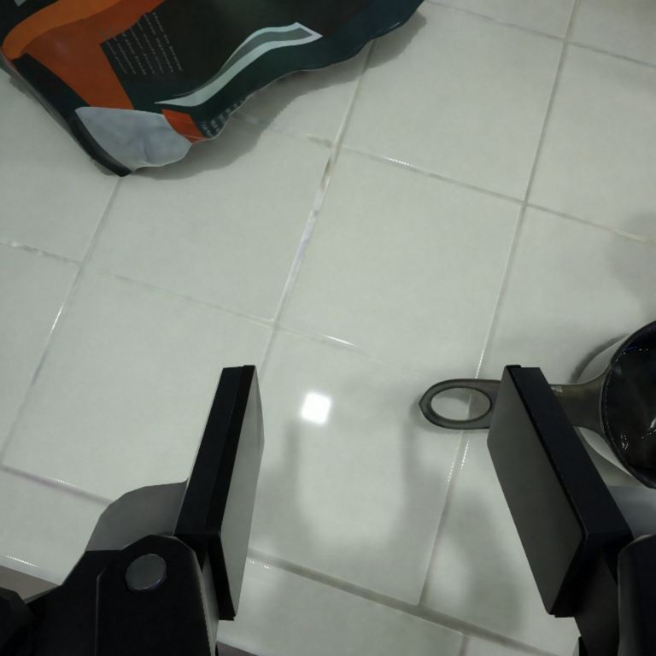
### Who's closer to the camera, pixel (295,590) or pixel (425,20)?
pixel (295,590)

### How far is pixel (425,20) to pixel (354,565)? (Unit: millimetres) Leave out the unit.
313

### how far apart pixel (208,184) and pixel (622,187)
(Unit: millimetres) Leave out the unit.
234

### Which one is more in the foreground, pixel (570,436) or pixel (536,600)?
pixel (570,436)

